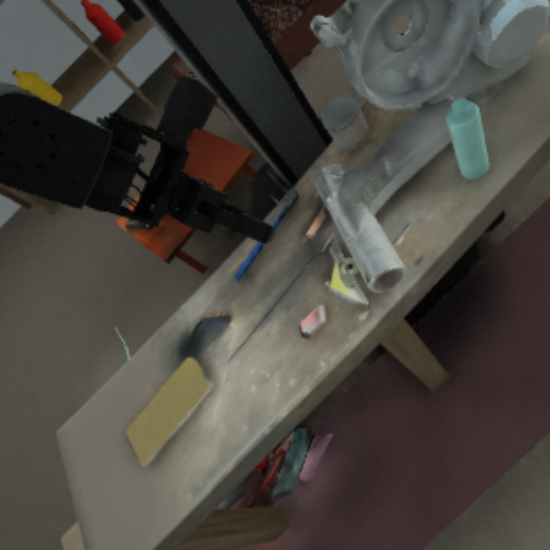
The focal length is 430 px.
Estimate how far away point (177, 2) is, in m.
0.693
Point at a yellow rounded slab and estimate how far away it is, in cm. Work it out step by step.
Pixel: (189, 385)
Endpoints: (134, 451), (203, 370)
Span in pixels = √((203 − 134)² + (451 − 370)²) = 106 px
True span ≈ 15.3 cm
Distance from the camera = focal length × true span ÷ span in pixels = 430 × 15.3 ÷ 106 = 62.1 cm
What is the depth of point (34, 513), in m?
1.559
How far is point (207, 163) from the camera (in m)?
1.624
